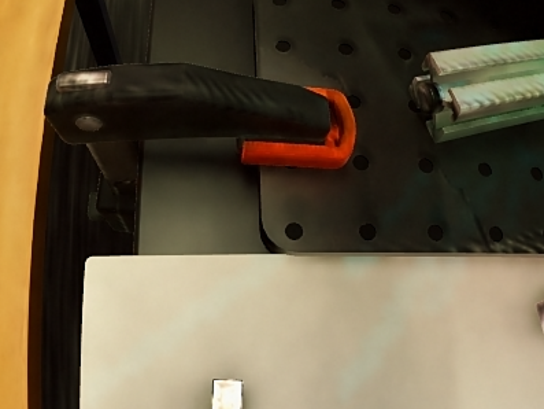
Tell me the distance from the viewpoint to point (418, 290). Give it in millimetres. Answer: 166 millimetres from the camera.
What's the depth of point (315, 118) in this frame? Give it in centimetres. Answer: The camera is 15.7 centimetres from point (315, 118).
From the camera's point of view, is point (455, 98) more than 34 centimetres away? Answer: No.
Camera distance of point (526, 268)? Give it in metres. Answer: Depth: 0.173 metres.
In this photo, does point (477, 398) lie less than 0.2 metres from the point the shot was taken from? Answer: Yes.
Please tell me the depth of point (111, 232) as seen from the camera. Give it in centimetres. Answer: That's 98.8 centimetres.
